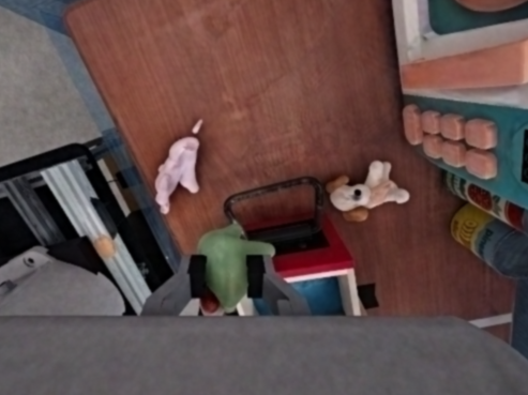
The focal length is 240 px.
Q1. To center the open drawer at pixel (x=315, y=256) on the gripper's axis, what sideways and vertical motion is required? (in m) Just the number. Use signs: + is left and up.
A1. [-0.079, -0.044]

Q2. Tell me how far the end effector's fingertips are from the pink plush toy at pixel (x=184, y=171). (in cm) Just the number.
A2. 13.1

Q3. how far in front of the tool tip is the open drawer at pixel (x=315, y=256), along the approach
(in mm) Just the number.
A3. 56

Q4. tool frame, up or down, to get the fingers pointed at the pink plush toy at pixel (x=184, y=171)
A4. up

